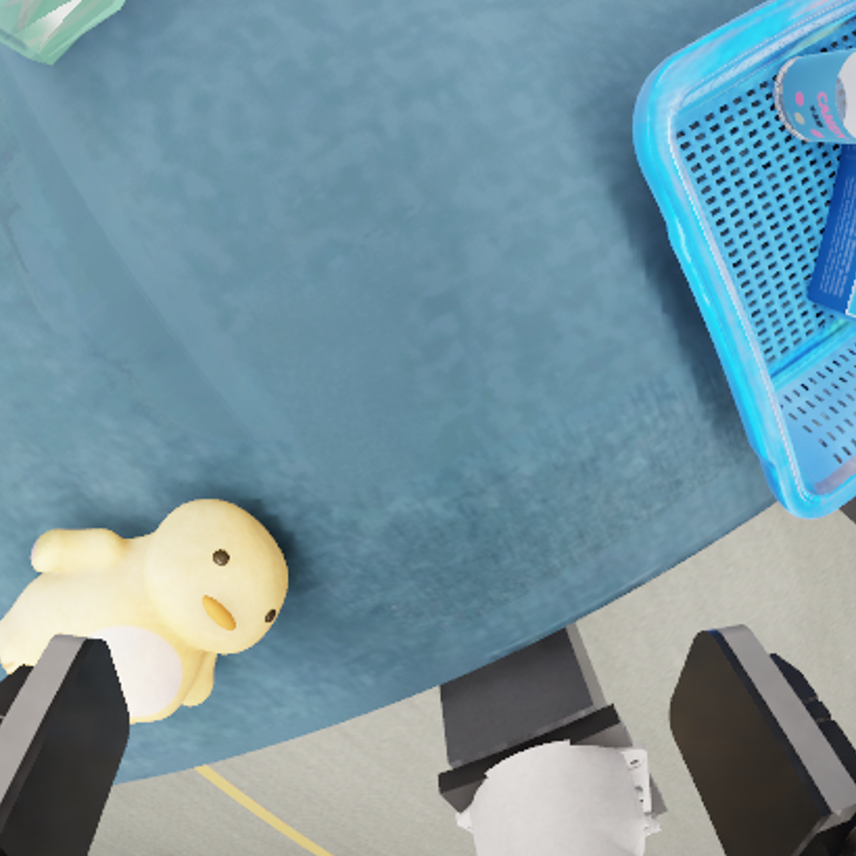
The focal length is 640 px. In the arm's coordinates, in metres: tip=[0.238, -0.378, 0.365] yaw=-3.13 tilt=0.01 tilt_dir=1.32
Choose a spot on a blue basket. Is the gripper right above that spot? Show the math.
Blue basket: pixel (729, 65)
Spot straight below the gripper: (380, 284)
Gap right in the picture ~ 0.149 m
Gap up in the picture ~ 0.121 m
Picture right, in the arm's axes = (cos(yaw), sin(yaw)) = (cos(-3.13), sin(-3.13)) = (-1.000, -0.012)
Picture up, in the arm's axes = (-sin(yaw), cos(yaw)) = (0.012, -1.000)
Move = gap right * picture right + gap up * picture up = 0.149 * (-1.000, -0.012) + 0.121 * (0.012, -1.000) = (-0.148, -0.123) m
Goal = tip + move = (0.238, -0.378) + (-0.148, -0.123) = (0.090, -0.501) m
Distance to move = sqrt((-0.148)**2 + (-0.123)**2) = 0.192 m
Lined up (within 0.02 m)? 0.192 >= 0.02, so no
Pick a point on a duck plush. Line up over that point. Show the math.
Duck plush: pixel (143, 616)
Spot straight below the gripper: (380, 284)
Gap right in the picture ~ -0.138 m
Gap up in the picture ~ -0.176 m
Picture right, in the arm's axes = (cos(yaw), sin(yaw)) = (cos(-3.13), sin(-3.13)) = (-1.000, -0.012)
Picture up, in the arm's axes = (-sin(yaw), cos(yaw)) = (0.012, -1.000)
Move = gap right * picture right + gap up * picture up = -0.138 * (-1.000, -0.012) + (-0.176) * (0.012, -1.000) = (0.136, 0.178) m
Goal = tip + move = (0.238, -0.378) + (0.136, 0.178) = (0.374, -0.200) m
Distance to move = sqrt(0.136**2 + 0.178**2) = 0.224 m
Lined up before moving (within 0.02 m)? 0.224 >= 0.02, so no
